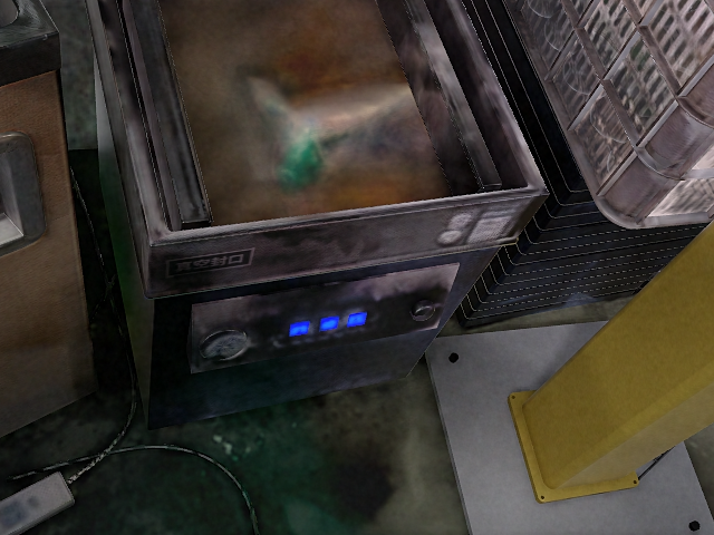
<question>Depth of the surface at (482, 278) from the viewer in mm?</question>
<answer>About 1473 mm from the camera.</answer>
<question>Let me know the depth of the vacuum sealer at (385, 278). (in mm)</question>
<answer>Roughly 1041 mm from the viewpoint.</answer>
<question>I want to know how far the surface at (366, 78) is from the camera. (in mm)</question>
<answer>It's 1072 mm away.</answer>
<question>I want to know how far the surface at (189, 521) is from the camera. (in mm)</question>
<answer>It's 1313 mm away.</answer>
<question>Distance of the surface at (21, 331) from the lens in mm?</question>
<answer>The depth is 1016 mm.</answer>
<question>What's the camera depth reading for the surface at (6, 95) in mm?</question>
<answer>It's about 672 mm away.</answer>
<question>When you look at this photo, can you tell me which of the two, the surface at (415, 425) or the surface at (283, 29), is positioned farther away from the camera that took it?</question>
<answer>The surface at (415, 425) is the more distant one.</answer>
